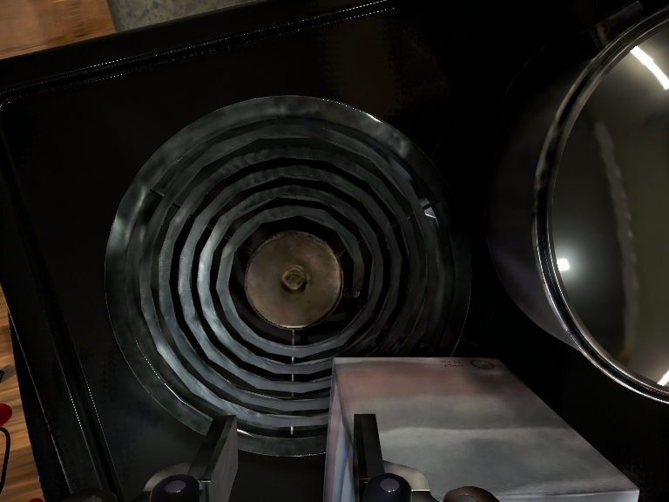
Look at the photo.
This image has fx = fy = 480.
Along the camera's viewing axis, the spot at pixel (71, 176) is two hundred ninety-seven millimetres out.
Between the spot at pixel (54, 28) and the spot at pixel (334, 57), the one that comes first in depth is the spot at pixel (334, 57).
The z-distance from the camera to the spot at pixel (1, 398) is one thousand one hundred eighty-six millimetres.
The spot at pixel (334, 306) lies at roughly three hundred ten millimetres from the camera.
